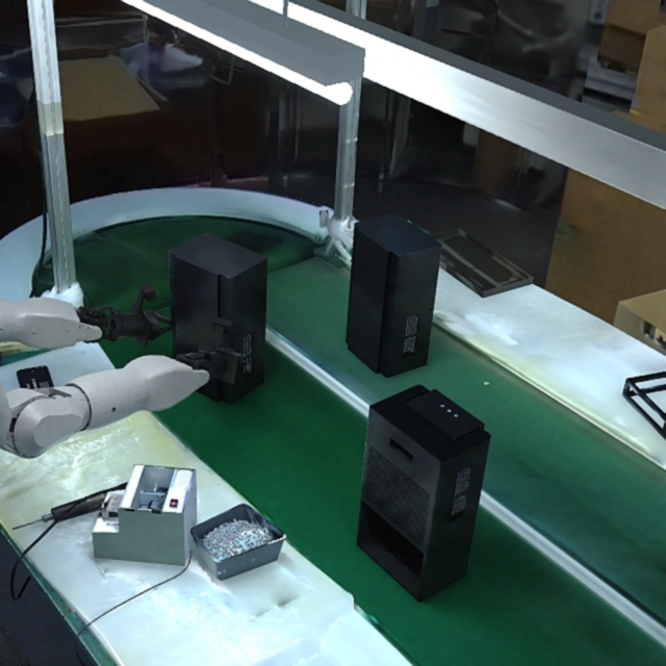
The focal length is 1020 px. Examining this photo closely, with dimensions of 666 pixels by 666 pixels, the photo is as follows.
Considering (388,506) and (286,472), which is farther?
(286,472)

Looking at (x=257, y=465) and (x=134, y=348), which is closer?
(x=257, y=465)

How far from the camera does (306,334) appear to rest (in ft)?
9.016

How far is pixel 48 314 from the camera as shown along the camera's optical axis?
226.0 centimetres

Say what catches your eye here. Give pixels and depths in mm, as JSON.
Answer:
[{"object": "grey screw feeder", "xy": [175, 504], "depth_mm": 1904}, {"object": "black housing", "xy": [375, 305], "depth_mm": 2529}]

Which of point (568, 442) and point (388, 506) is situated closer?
point (388, 506)

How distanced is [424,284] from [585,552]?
2.463ft

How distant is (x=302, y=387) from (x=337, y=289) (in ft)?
1.642

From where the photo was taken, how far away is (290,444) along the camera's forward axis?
7.708 feet

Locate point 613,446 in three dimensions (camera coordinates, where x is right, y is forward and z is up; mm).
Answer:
(660, 2411, -268)

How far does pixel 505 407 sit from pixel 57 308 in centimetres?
109.1

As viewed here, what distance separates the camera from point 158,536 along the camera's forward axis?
192.4 centimetres

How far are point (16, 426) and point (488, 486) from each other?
1.031 m

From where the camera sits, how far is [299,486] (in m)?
2.230

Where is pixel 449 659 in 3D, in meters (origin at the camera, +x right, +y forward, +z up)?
(0.210, 1.857, -0.591)

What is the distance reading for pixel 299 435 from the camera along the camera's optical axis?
7.809ft

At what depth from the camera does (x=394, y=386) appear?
256.8cm

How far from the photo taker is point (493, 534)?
213.8 cm
